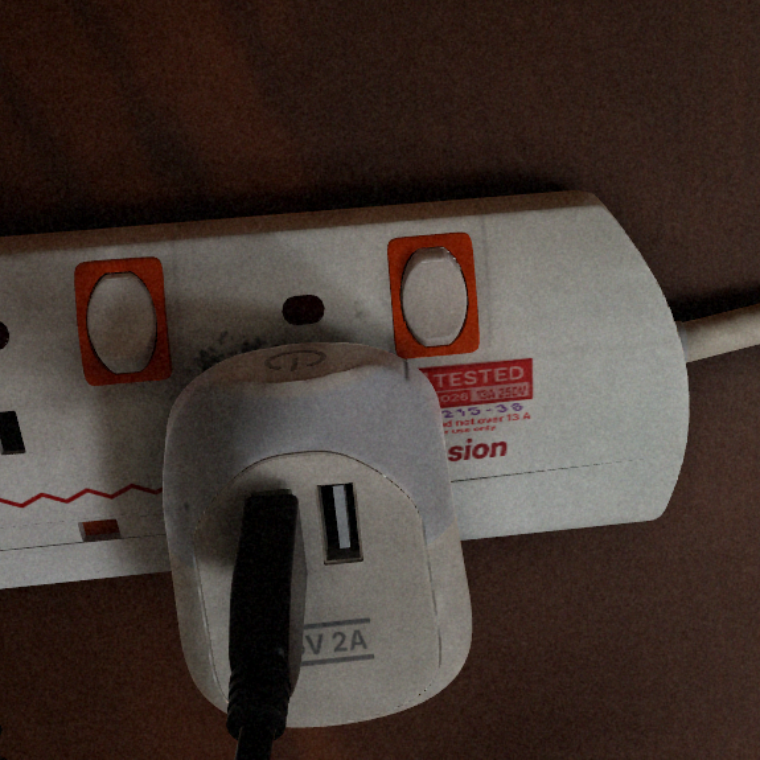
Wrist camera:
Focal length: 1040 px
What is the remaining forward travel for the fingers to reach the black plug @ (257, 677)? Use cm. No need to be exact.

About 3 cm along the axis.

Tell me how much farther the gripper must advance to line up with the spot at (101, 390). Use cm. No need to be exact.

Still 9 cm.

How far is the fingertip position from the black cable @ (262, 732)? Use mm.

The black cable @ (262, 732) is 36 mm away.

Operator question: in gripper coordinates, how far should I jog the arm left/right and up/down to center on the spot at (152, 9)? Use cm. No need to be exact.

In the end effector's frame, pointing the fingers straight at the spot at (152, 9) calls for a shift of 4 cm left and 5 cm up.

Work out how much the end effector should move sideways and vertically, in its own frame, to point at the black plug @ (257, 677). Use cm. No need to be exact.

The gripper should go 2 cm left and 2 cm down.

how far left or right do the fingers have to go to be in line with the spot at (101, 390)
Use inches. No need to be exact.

Just about 2 in left.

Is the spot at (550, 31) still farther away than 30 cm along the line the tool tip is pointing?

no

